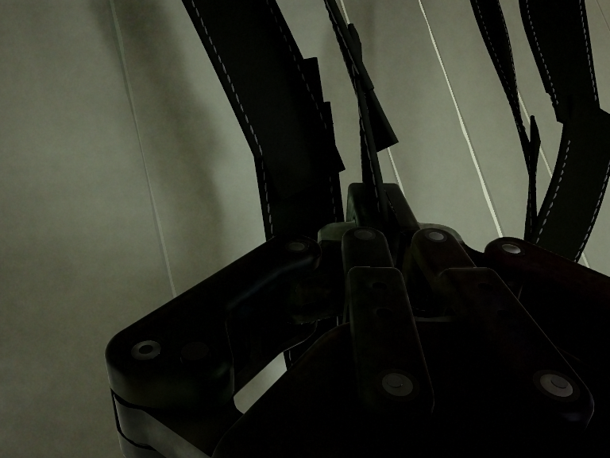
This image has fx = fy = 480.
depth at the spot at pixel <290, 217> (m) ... 0.18
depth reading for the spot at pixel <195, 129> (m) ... 0.28
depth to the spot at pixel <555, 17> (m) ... 0.23
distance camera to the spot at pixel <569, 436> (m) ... 0.07
